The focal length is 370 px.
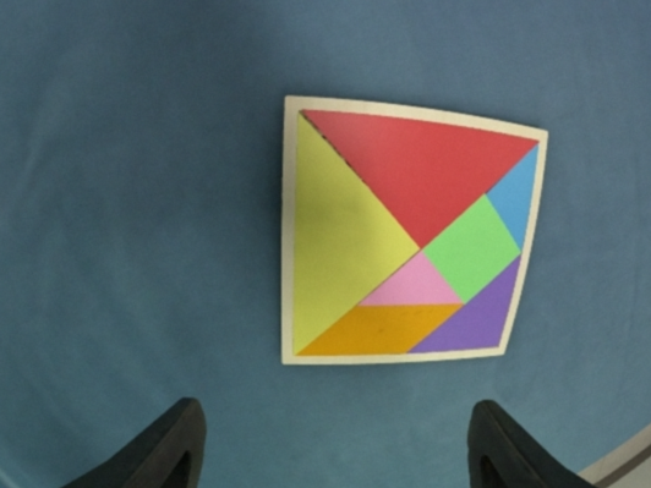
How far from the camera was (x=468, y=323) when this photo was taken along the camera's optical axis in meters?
0.193

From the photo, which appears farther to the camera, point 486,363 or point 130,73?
point 486,363

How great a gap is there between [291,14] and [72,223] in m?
0.148

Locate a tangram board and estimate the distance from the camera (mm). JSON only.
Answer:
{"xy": [291, 131], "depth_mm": 154}

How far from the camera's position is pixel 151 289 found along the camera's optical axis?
0.580 feet

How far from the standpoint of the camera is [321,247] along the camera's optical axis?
171 mm

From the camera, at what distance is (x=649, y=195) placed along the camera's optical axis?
19.0 cm

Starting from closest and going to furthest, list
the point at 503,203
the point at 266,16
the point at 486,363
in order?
the point at 266,16 < the point at 503,203 < the point at 486,363

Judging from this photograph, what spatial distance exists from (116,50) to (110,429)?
0.764 feet

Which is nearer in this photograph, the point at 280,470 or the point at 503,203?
the point at 503,203

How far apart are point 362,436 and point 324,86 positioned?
20.8cm

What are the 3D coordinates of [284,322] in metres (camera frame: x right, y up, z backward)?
(-0.020, -0.039, -0.181)

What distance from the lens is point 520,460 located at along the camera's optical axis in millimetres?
63

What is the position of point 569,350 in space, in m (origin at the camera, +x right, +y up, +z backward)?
(0.175, -0.076, -0.221)

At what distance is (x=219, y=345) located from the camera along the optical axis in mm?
190

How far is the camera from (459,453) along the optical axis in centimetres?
24.0

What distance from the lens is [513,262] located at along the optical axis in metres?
0.184

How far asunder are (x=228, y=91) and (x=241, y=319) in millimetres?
112
